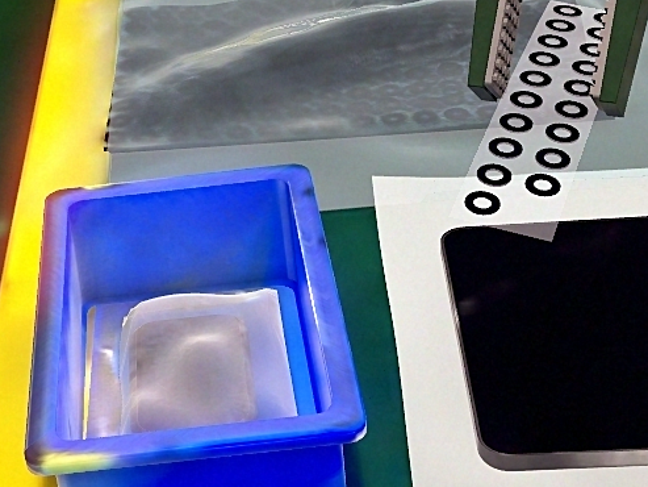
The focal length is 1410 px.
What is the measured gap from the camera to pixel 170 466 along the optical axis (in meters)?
0.412

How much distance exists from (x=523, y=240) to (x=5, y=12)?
385mm

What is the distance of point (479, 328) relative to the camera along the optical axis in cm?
49.5

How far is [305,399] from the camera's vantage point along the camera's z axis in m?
0.489

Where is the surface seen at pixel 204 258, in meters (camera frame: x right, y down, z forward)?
(-0.046, 0.006, 0.537)

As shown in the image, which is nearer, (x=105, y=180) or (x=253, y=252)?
(x=253, y=252)

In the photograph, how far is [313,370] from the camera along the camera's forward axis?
499 millimetres

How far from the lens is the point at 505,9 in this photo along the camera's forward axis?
42.3 centimetres

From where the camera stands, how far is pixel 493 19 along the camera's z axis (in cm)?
42.1

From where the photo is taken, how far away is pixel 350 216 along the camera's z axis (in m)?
0.588

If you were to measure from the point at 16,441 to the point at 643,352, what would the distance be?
0.698 feet

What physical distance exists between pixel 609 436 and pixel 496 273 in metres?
0.093

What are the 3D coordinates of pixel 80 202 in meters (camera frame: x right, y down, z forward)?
(-0.090, -0.015, 0.516)

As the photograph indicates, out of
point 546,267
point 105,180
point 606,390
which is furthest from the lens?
point 105,180

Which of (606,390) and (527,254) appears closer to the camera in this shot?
(606,390)

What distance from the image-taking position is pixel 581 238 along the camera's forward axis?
1.766 feet

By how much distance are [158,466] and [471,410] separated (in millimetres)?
109
